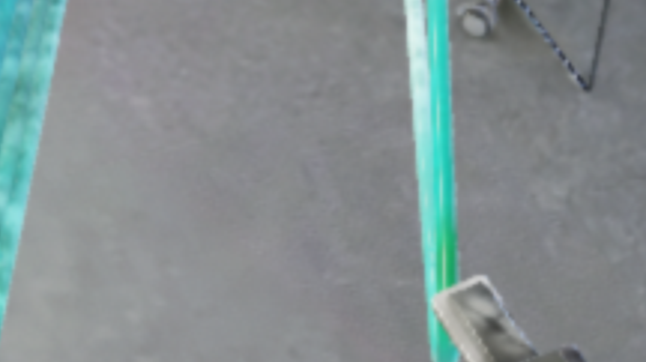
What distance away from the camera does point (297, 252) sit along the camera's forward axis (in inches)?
87.35

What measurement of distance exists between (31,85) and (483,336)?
12.02 inches

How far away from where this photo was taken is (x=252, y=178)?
234.5 cm

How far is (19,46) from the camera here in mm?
594

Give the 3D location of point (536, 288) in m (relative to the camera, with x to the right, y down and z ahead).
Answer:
(0.406, 0.206, 2.160)

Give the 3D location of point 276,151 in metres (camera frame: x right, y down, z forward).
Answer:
(-0.100, -0.064, 2.393)

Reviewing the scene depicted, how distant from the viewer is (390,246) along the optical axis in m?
2.226

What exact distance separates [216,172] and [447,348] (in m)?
1.941

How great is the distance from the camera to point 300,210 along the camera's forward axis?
228.7cm

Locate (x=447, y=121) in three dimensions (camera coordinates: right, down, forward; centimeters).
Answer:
(5.0, -2.4, 45.9)

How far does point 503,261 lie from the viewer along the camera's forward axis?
220.1 cm

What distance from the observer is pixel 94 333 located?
2.098 meters

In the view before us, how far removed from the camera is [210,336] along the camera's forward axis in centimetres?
209.3

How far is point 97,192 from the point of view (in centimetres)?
232.3
